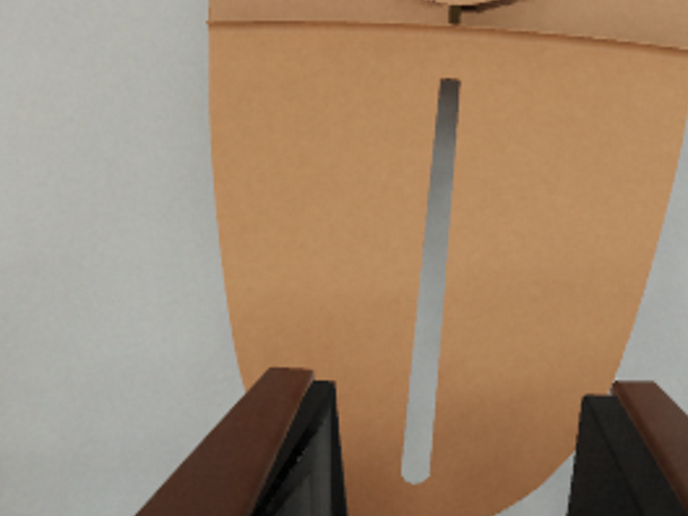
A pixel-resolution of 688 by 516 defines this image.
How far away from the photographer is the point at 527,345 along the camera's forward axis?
9.9 cm

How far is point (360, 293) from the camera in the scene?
106 mm

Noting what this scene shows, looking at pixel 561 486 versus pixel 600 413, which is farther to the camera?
pixel 561 486

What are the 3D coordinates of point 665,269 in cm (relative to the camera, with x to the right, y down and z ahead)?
(10.0, 0.3, 20.6)

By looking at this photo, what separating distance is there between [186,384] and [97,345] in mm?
35

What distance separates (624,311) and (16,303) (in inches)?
8.34

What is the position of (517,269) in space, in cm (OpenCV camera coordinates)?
(2.6, 0.2, 10.5)

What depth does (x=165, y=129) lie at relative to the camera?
0.723ft

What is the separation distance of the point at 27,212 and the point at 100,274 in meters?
0.04

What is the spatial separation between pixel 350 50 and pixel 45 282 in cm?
15.9

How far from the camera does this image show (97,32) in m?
0.22

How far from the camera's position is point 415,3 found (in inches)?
4.97

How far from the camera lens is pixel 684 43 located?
0.12m

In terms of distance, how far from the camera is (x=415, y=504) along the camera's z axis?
89 mm

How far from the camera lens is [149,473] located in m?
0.24

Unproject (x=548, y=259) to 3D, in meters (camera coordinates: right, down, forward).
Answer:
(0.031, 0.000, 0.106)

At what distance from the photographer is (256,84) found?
0.13m

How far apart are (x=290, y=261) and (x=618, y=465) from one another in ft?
0.23

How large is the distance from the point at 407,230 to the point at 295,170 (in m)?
0.02
